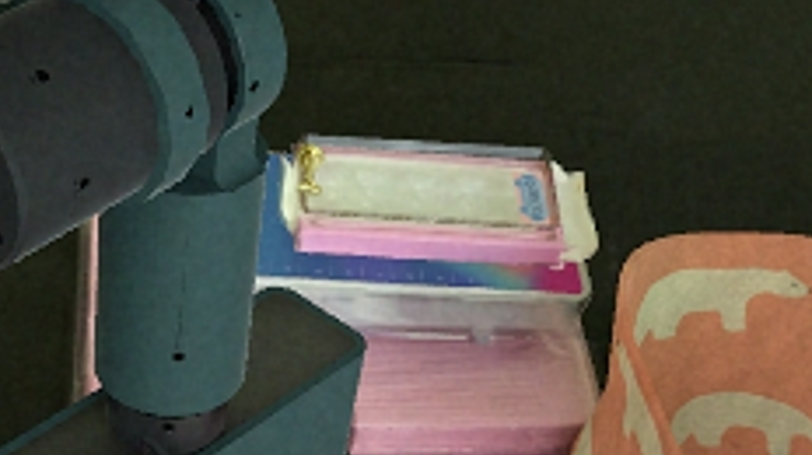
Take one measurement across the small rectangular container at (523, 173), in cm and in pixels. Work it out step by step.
Real size: about 11.5 cm
Edge pixels: (315, 173), (556, 189)
Size in the image = sqrt((556 - 315)^2 + (189 - 173)^2) = 242 px
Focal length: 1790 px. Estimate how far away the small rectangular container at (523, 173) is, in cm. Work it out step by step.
Distance from the camera = focal length * real size / size in the image = 1790 * 11.5 / 242 = 85.1 cm
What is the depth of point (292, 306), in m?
0.612
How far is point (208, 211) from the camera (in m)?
0.485
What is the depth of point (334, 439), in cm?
61.6
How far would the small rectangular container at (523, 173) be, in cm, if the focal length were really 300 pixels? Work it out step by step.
Distance from the camera = focal length * real size / size in the image = 300 * 11.5 / 242 = 14.3 cm
